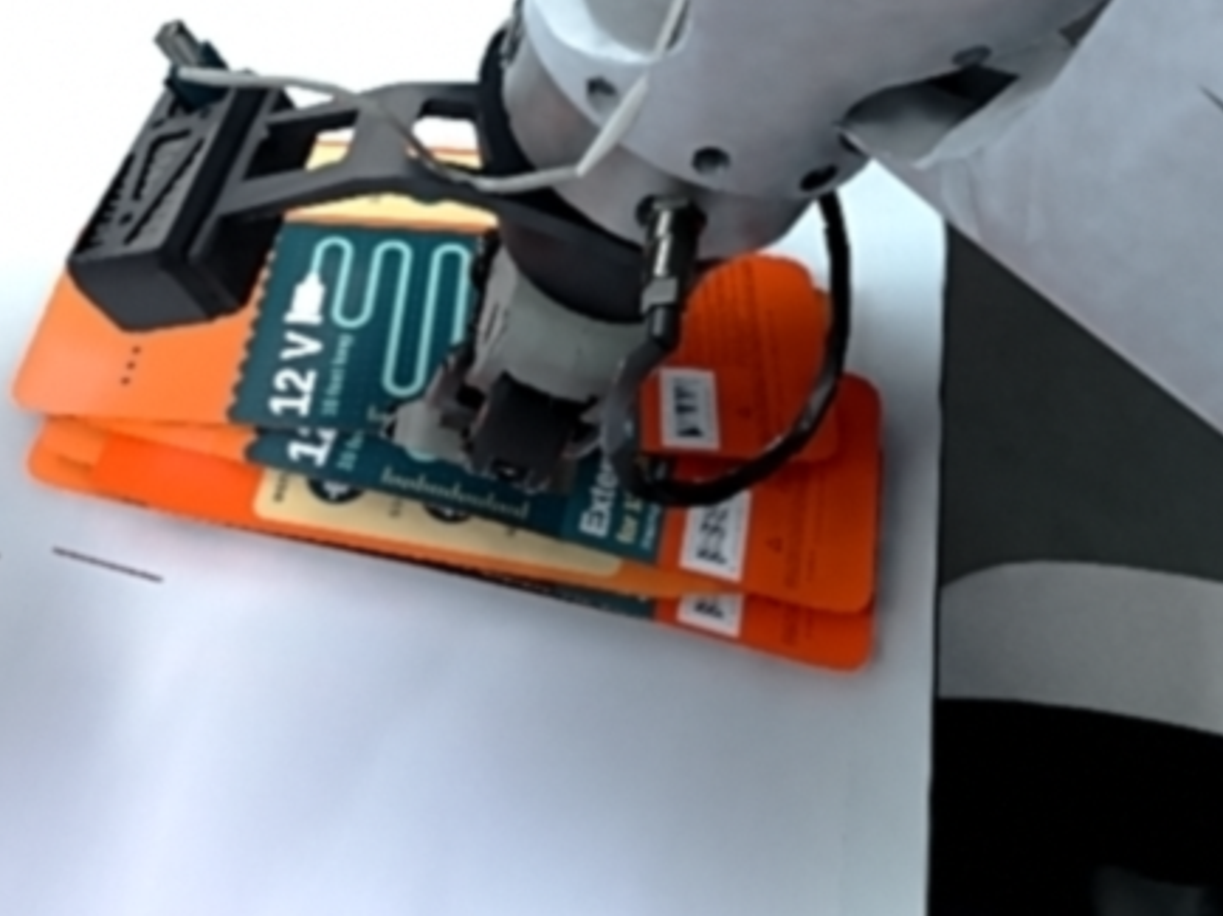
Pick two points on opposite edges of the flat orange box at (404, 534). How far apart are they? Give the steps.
Real size ≈ 20.3 cm
Endpoints: (96, 461), (664, 597)
Size in pixels = √((664 − 96)² + (597 − 461)²) = 584 px
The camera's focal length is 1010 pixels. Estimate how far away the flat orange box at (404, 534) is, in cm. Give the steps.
Depth = focal length × real size ÷ size in pixels = 1010 × 20.3 ÷ 584 = 35.1 cm
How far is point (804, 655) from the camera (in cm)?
33.5
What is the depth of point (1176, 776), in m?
0.694
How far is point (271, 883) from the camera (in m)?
0.294
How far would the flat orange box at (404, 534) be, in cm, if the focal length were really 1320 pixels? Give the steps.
Depth = focal length × real size ÷ size in pixels = 1320 × 20.3 ÷ 584 = 45.9 cm
